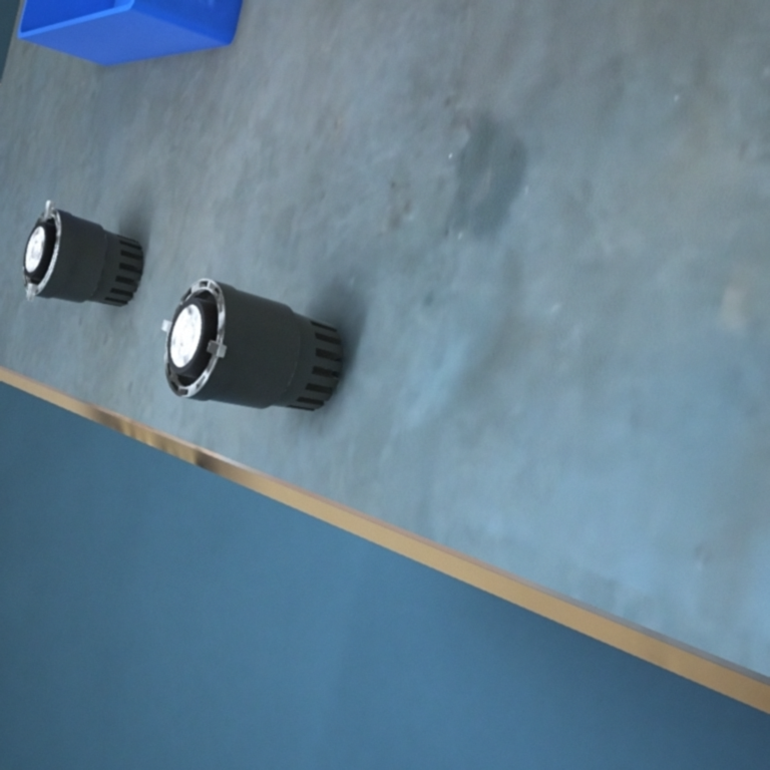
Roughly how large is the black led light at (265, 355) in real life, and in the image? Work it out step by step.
Physical span ≈ 9.5 cm
Edges: (161, 329), (332, 372)
Apparent span = sqrt((332 - 161)^2 + (372 - 329)^2) = 176 px
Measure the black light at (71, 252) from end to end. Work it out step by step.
Physical span ≈ 8.3 cm
Edges: (25, 249), (143, 257)
Apparent span = sqrt((143 - 25)^2 + (257 - 249)^2) = 118 px
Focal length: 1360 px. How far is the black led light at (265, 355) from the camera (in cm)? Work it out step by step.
Depth = focal length * physical span / apparent span = 1360 * 9.5 / 176 = 73.4 cm
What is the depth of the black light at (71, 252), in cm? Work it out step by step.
Depth = focal length * physical span / apparent span = 1360 * 8.3 / 118 = 95.7 cm
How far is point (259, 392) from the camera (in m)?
0.711
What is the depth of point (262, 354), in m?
0.700
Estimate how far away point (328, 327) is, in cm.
74.3
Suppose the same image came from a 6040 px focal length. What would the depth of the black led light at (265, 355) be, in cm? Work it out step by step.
Depth = focal length * physical span / apparent span = 6040 * 9.5 / 176 = 326.0 cm
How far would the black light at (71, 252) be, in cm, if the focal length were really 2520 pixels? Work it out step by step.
Depth = focal length * physical span / apparent span = 2520 * 8.3 / 118 = 177.3 cm
